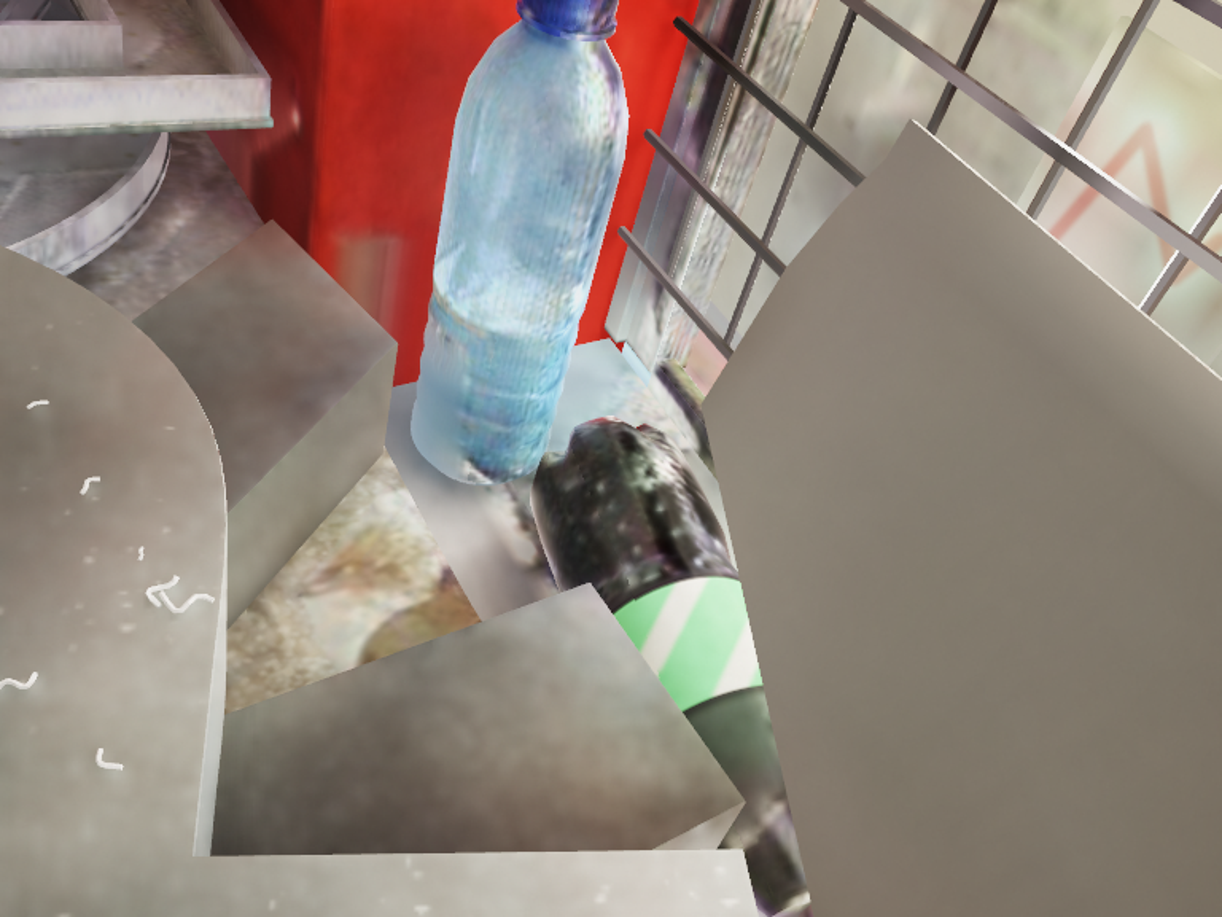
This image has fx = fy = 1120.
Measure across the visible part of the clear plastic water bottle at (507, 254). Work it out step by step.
Actual size ≈ 5.8 cm
Endpoints: (438, 237), (593, 276)
Apparent size = √((593 - 438)² + (276 - 237)²) = 160 px
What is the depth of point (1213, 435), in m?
0.206
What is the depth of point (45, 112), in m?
0.364
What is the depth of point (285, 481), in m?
0.318
